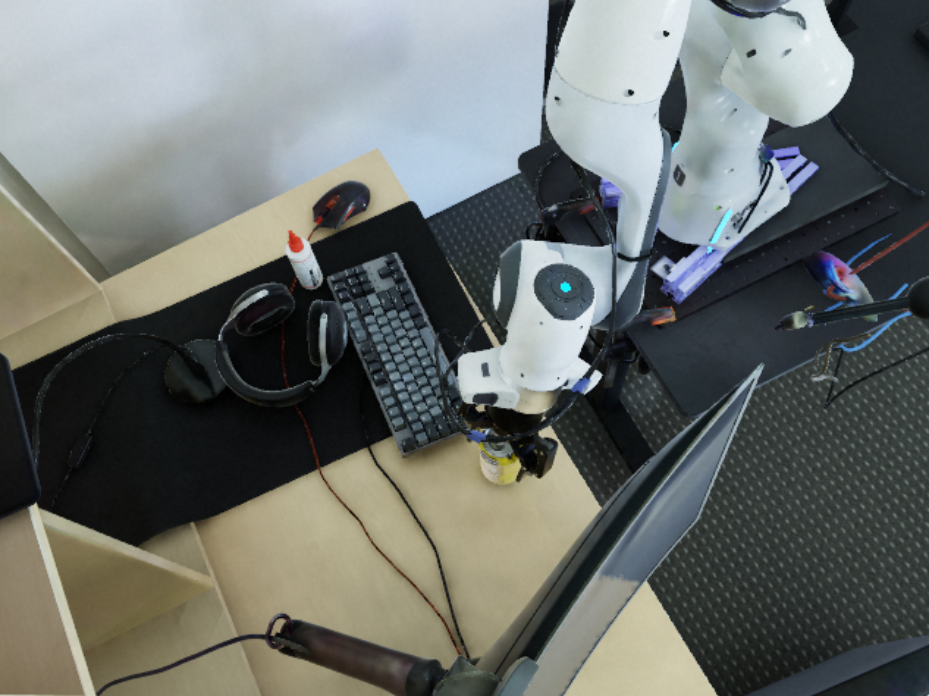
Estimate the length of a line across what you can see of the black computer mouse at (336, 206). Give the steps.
Actual size ≈ 11.8 cm
Opposite edges: (314, 221), (368, 186)
Size in the image = √((368 - 314)² + (221 - 186)²) = 64 px
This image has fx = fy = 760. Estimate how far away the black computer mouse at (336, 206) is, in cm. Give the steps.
Distance from the camera = focal length × actual size / size in the image = 760 × 11.8 / 64 = 140.1 cm
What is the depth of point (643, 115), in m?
0.720
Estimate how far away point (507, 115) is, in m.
2.033
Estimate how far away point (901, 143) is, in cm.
133.5
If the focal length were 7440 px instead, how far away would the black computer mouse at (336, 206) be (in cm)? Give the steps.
Distance from the camera = focal length × actual size / size in the image = 7440 × 11.8 / 64 = 1371.8 cm
